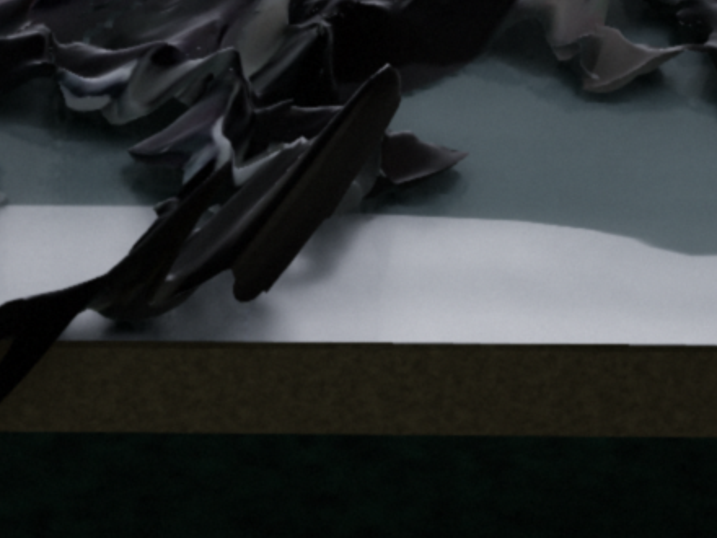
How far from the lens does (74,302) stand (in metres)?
0.834

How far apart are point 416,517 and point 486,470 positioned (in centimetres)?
7.7

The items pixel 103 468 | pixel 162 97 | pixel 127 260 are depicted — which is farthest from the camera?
pixel 103 468

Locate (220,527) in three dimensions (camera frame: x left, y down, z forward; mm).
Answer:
(98, 183, 2027)

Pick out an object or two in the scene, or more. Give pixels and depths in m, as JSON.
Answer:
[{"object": "pointed dark grey scrap", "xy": [307, 178], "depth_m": 0.828}]

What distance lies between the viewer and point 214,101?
36.40 inches

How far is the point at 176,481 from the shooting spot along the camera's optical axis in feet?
6.805

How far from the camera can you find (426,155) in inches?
36.39

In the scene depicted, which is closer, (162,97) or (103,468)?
(162,97)

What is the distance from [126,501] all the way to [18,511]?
0.077 m

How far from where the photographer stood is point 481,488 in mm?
2065

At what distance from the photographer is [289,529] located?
79.73 inches

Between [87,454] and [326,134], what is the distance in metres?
1.299

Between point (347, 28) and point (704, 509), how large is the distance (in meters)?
1.117

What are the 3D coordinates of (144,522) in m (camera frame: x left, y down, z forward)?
(0.153, 0.181, 2.033)

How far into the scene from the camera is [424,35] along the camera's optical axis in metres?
0.996

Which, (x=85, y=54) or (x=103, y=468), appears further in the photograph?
(x=103, y=468)

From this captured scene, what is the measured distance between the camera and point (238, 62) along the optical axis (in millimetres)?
936
